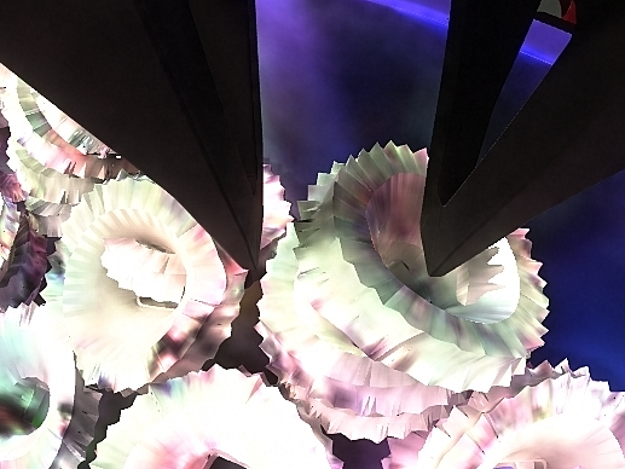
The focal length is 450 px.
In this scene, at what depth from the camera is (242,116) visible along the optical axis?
3.00 inches

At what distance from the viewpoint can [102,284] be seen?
0.429 ft

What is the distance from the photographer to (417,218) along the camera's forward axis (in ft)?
0.375

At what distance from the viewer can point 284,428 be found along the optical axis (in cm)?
10.3

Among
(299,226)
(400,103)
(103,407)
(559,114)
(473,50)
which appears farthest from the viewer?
(103,407)

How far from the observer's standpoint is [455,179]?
0.081 m

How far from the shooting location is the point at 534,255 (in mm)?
117

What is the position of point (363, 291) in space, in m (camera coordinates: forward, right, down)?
(0.078, 0.009, 0.010)

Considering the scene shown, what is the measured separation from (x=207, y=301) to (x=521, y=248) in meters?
0.081

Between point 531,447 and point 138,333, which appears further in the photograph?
point 138,333

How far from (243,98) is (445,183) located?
0.131 feet

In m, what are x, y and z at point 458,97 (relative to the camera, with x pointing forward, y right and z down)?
(0.074, 0.026, -0.024)

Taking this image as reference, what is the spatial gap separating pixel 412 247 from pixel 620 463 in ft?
0.257

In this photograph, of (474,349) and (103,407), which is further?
(103,407)

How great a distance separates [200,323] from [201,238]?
21mm

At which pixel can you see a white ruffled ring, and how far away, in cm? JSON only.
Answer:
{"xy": [378, 262], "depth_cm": 8.4}

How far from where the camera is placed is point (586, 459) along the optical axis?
8.7 cm

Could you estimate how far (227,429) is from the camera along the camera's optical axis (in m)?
0.110
